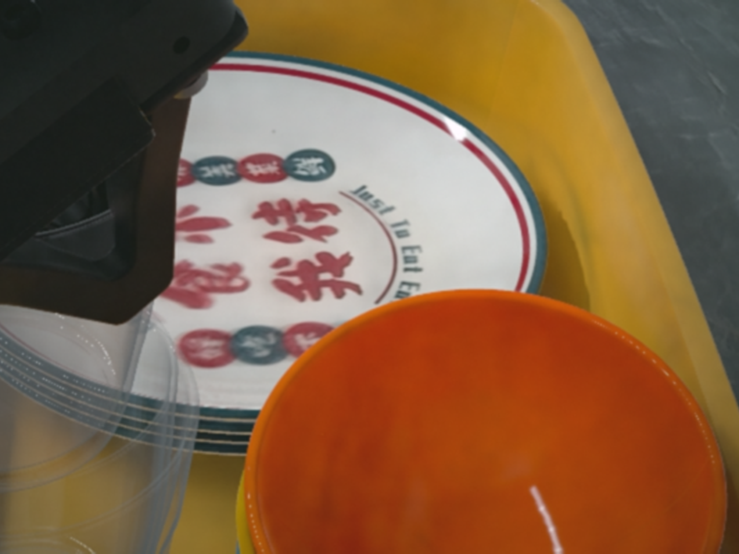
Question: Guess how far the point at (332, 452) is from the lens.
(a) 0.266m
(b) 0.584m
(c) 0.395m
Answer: (c) 0.395m

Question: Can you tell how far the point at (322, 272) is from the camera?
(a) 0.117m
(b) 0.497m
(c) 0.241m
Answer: (b) 0.497m

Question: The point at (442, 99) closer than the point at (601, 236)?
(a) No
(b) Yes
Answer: (a) No

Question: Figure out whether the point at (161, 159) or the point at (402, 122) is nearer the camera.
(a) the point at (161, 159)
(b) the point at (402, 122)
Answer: (a) the point at (161, 159)

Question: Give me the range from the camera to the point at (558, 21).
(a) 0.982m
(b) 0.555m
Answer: (b) 0.555m

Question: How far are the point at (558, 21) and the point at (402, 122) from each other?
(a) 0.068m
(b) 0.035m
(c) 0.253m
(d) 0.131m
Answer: (a) 0.068m

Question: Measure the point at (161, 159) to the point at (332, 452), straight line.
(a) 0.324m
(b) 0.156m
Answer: (b) 0.156m

